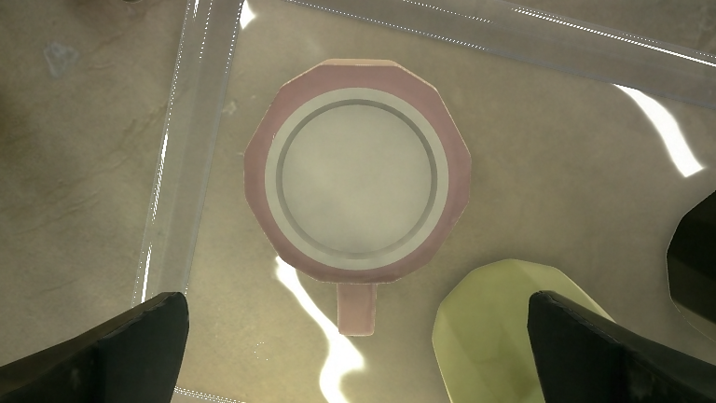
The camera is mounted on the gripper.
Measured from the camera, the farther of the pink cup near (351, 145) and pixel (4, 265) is pixel (4, 265).
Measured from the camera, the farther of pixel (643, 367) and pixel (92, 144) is pixel (92, 144).
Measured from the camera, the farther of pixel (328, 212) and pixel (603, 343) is pixel (328, 212).
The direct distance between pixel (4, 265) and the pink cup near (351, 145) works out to 22.7 cm.
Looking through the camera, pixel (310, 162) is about 16.7 cm away.
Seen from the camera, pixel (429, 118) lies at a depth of 16.3 cm.
